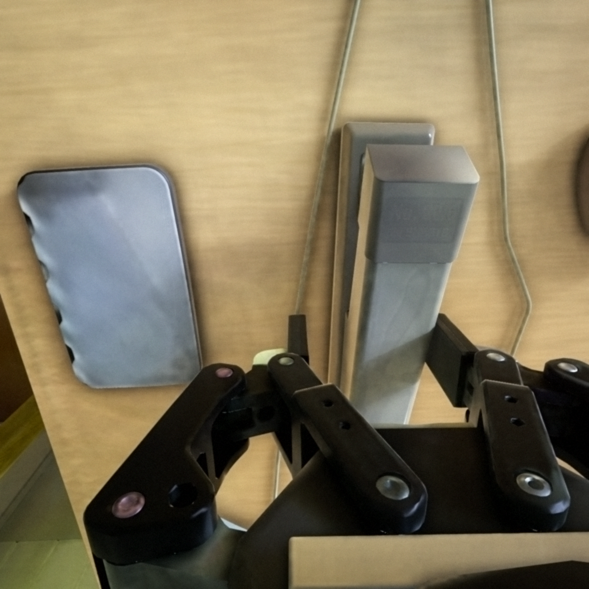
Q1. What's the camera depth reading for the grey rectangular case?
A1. Approximately 17.6 cm.

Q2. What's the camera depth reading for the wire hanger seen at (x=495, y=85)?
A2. Approximately 16.3 cm.

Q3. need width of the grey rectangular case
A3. Approximately 6.6 cm.

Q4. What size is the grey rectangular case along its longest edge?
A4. Approximately 10.9 cm.

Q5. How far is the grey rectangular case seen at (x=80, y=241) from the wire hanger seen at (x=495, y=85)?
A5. Approximately 18.8 cm.

